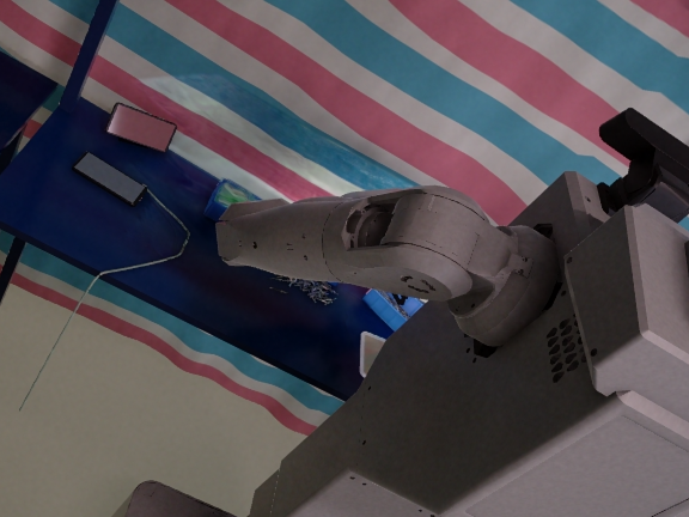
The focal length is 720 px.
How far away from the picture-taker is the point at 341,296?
1.659m

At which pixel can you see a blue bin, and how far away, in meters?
(373, 303), 1.678 meters

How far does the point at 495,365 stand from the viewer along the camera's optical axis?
868 millimetres

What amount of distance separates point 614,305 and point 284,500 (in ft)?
2.504

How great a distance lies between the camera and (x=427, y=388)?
987 millimetres

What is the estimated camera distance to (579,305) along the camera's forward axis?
0.713m

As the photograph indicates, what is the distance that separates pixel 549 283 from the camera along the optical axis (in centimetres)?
84.9

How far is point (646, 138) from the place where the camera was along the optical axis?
0.909 m

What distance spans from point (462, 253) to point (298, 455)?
2.018 ft

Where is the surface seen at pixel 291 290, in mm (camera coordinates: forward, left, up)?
(1576, 118, -70)

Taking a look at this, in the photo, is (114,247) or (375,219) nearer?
(375,219)

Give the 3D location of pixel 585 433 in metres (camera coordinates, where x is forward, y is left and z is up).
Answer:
(0.703, -0.231, -0.168)

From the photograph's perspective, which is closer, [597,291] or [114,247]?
[597,291]

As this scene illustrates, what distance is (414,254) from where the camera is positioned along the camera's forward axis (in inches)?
32.39

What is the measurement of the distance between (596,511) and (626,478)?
0.068m

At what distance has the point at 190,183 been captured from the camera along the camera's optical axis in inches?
63.54

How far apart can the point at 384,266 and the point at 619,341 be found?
29.3 centimetres

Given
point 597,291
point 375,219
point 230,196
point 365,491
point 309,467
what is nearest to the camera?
point 597,291
